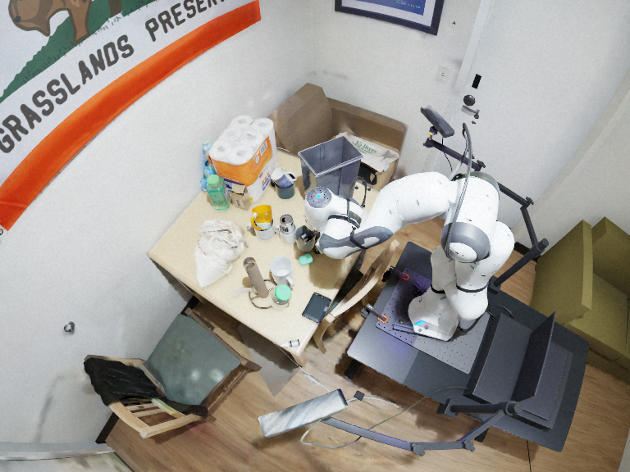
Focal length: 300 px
Question: Say how far the orange mug located at <266, 211> is from the laptop located at <550, 364>. Use centimeters.
Answer: It comes to 142.0 centimeters.

Question: How far does the white mug located at <285, 271> sit from point <499, 299> (centimeters)?
Answer: Around 100.3 centimeters, point to point.

Question: So how far away from us is the orange mug located at <266, 211> in this picture (centimeters)?
Answer: Around 124.0 centimeters.

